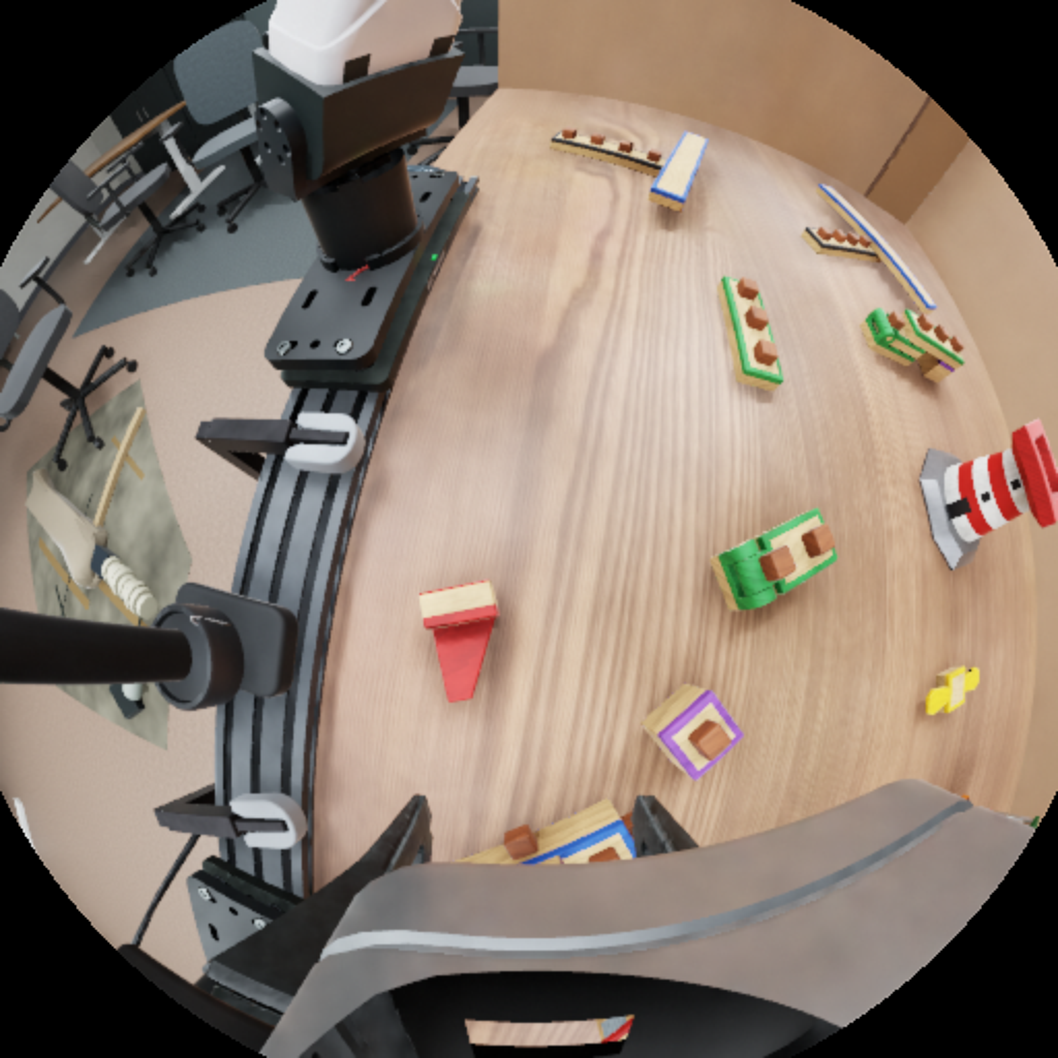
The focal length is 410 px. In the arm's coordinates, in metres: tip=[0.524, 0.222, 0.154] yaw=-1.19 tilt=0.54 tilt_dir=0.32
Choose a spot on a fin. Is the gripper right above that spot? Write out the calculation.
Fin: pixel (457, 608)
Spot straight below the gripper: (525, 740)
Gap right in the picture: about -0.029 m
Gap up in the picture: about 0.064 m
Picture right, in the arm's axes = (cos(yaw), sin(yaw)) = (cos(-1.19), sin(-1.19)) = (0.372, -0.928)
Picture up, in the arm's axes = (-sin(yaw), cos(yaw)) = (0.928, 0.372)
Move = gap right * picture right + gap up * picture up = -0.029 * (0.372, -0.928) + 0.064 * (0.928, 0.372) = (0.049, 0.051) m
Goal = tip + move = (0.524, 0.222) + (0.049, 0.051) = (0.573, 0.273) m
Distance to move = sqrt(0.049^2 + 0.051^2) = 0.071 m
Lined up (within 0.02 m)? 0.071 >= 0.02, so no
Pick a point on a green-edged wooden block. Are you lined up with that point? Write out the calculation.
Green-edged wooden block: pixel (749, 348)
Spot straight below the gripper: (525, 740)
Gap right in the picture: about 0.148 m
Gap up in the picture: about 0.229 m
Picture right, in the arm's axes = (cos(yaw), sin(yaw)) = (cos(-1.19), sin(-1.19)) = (0.372, -0.928)
Picture up, in the arm's axes = (-sin(yaw), cos(yaw)) = (0.928, 0.372)
Move = gap right * picture right + gap up * picture up = 0.148 * (0.372, -0.928) + 0.229 * (0.928, 0.372) = (0.268, -0.052) m
Goal = tip + move = (0.524, 0.222) + (0.268, -0.052) = (0.792, 0.170) m
Distance to move = sqrt(0.268^2 + (-0.052)^2) = 0.273 m
Lined up (within 0.02 m)? 0.273 >= 0.02, so no
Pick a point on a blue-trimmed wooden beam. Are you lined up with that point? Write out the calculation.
Blue-trimmed wooden beam: pixel (670, 191)
Spot straight below the gripper: (525, 740)
Gap right in the picture: about 0.122 m
Gap up in the picture: about 0.398 m
Picture right, in the arm's axes = (cos(yaw), sin(yaw)) = (cos(-1.19), sin(-1.19)) = (0.372, -0.928)
Picture up, in the arm's axes = (-sin(yaw), cos(yaw)) = (0.928, 0.372)
Move = gap right * picture right + gap up * picture up = 0.122 * (0.372, -0.928) + 0.398 * (0.928, 0.372) = (0.415, 0.035) m
Goal = tip + move = (0.524, 0.222) + (0.415, 0.035) = (0.939, 0.257) m
Distance to move = sqrt(0.415^2 + 0.035^2) = 0.416 m
Lined up (within 0.02 m)? 0.416 >= 0.02, so no
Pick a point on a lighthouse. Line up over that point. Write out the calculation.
Lighthouse: pixel (963, 513)
Spot straight below the gripper: (525, 740)
Gap right in the picture: about 0.352 m
Gap up in the picture: about 0.116 m
Picture right, in the arm's axes = (cos(yaw), sin(yaw)) = (cos(-1.19), sin(-1.19)) = (0.372, -0.928)
Picture up, in the arm's axes = (-sin(yaw), cos(yaw)) = (0.928, 0.372)
Move = gap right * picture right + gap up * picture up = 0.352 * (0.372, -0.928) + 0.116 * (0.928, 0.372) = (0.239, -0.284) m
Goal = tip + move = (0.524, 0.222) + (0.239, -0.284) = (0.763, -0.062) m
Distance to move = sqrt(0.239^2 + (-0.284)^2) = 0.371 m
Lined up before moving (within 0.02 m)? 0.371 >= 0.02, so no
